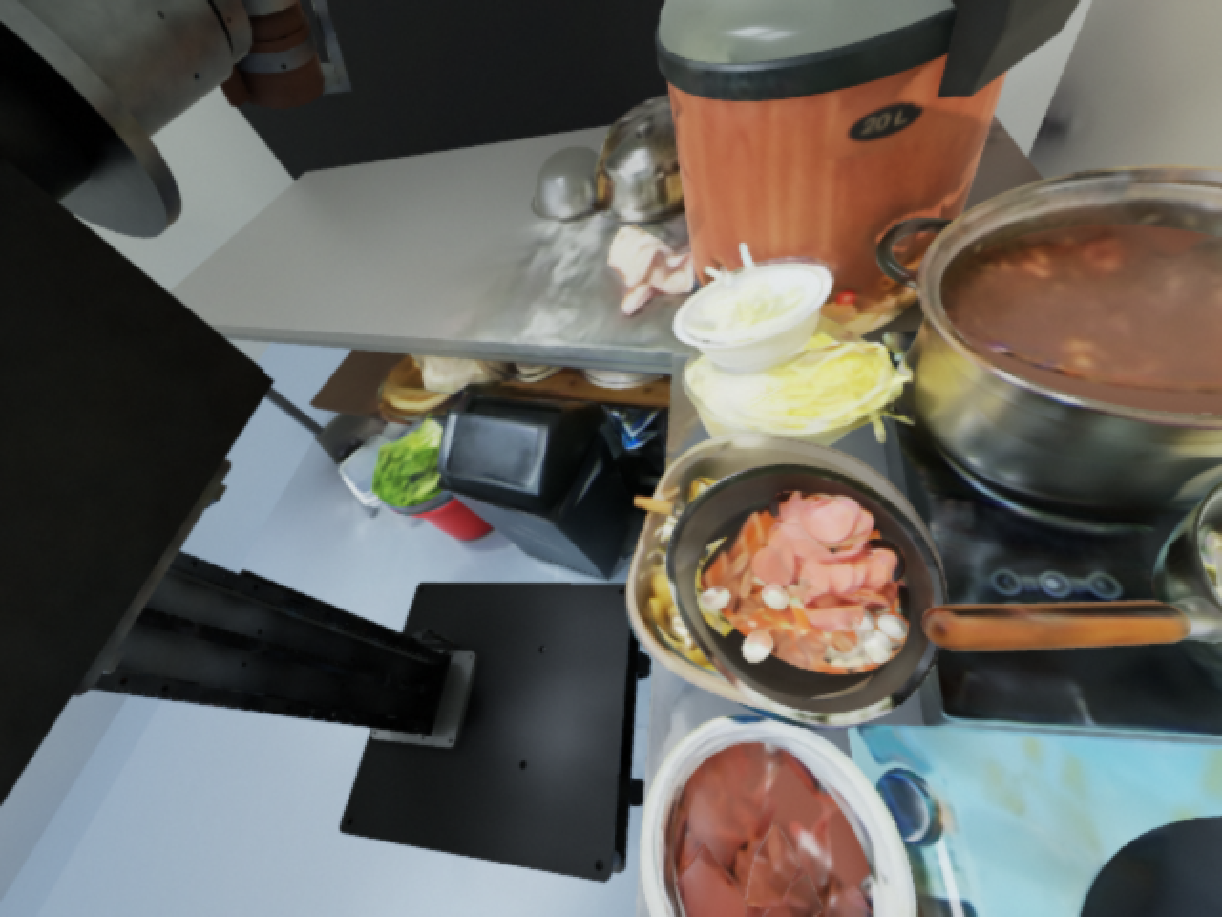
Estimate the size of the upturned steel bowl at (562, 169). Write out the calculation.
Actual span ≈ 16.4 cm
Opposite edges: (562, 217), (567, 147)
Apparent span = √((567 − 562)² + (217 − 147)²) = 70 px
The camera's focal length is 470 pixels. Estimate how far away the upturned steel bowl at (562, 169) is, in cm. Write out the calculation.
Depth = focal length × actual span / apparent span = 470 × 16.4 / 70 = 110.1 cm
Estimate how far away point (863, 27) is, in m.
0.38
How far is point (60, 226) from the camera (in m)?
0.25
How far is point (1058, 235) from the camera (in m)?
0.43
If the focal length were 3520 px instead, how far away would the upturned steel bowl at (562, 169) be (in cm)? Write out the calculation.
Depth = focal length × actual span / apparent span = 3520 × 16.4 / 70 = 824.7 cm
